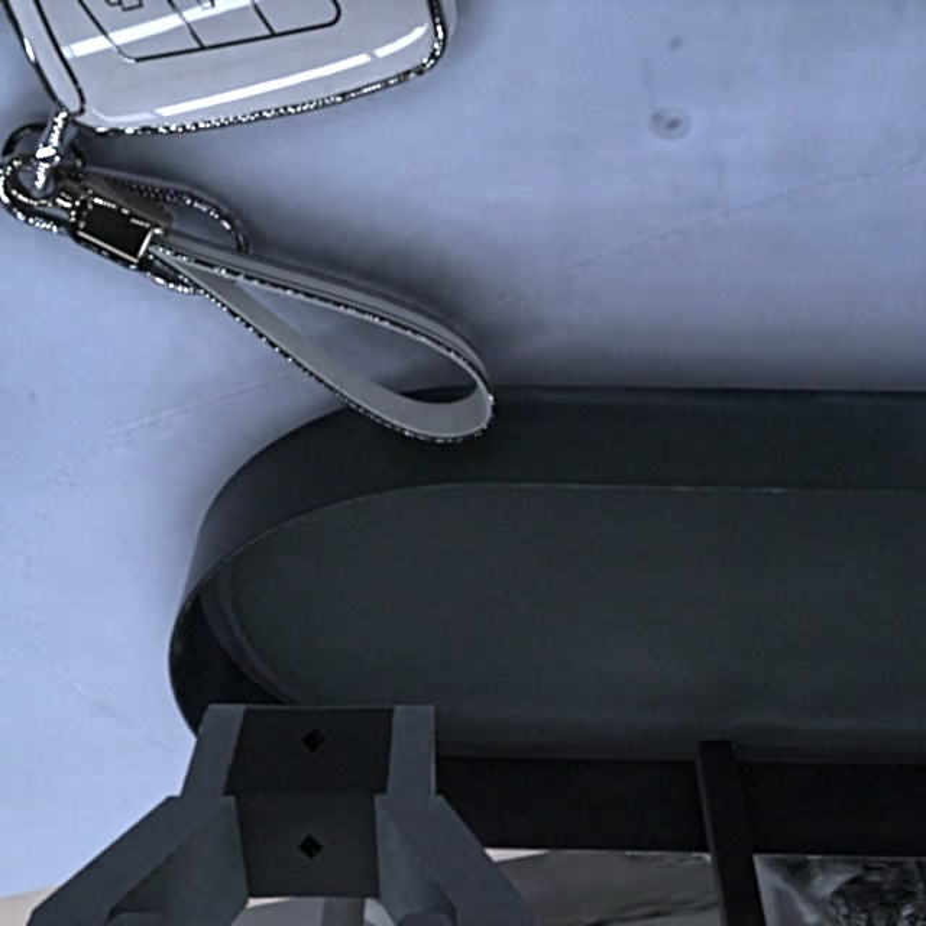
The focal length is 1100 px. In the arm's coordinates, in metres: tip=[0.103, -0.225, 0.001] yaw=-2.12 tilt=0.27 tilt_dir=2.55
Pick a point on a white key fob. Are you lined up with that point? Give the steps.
White key fob: pixel (151, 75)
Spot straight below the gripper: (375, 311)
Offset right in the picture ~ -0.032 m
Offset up in the picture ~ 0.051 m
Picture right, in the arm's axes = (cos(yaw), sin(yaw)) = (cos(-2.12), sin(-2.12)) = (-0.522, -0.853)
Picture up, in the arm's axes = (-sin(yaw), cos(yaw)) = (0.853, -0.522)
Move = offset right * picture right + offset up * picture up = -0.032 * (-0.522, -0.853) + 0.051 * (0.853, -0.522) = (0.060, 0.001) m
New position = tip + move = (0.103, -0.225) + (0.060, 0.001) = (0.163, -0.224) m
Distance to move = sqrt(0.060**2 + 0.001**2) = 0.060 m
Lined up (within 0.02 m)? 0.060 >= 0.02, so no
